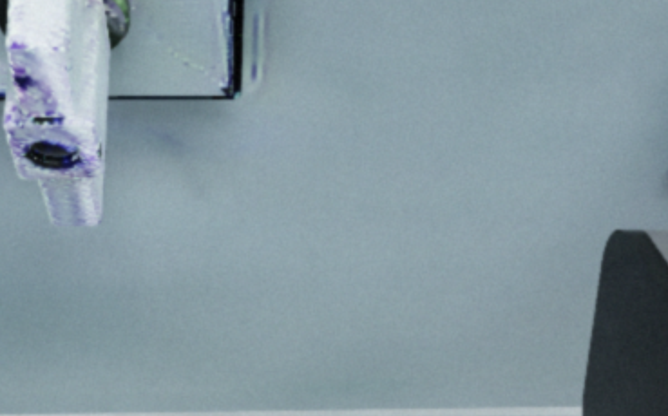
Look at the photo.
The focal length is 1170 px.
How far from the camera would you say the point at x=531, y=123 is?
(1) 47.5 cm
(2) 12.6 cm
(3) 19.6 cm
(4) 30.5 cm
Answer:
3
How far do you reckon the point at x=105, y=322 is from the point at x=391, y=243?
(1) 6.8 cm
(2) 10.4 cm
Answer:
1
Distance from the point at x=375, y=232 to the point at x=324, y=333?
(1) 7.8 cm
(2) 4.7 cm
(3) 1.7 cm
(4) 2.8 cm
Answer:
2
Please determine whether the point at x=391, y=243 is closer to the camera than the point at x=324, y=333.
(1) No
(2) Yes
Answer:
2
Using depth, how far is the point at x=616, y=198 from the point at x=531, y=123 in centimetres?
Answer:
3.2 cm
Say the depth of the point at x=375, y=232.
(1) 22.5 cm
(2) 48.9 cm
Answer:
1
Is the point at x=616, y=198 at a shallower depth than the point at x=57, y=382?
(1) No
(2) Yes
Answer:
2
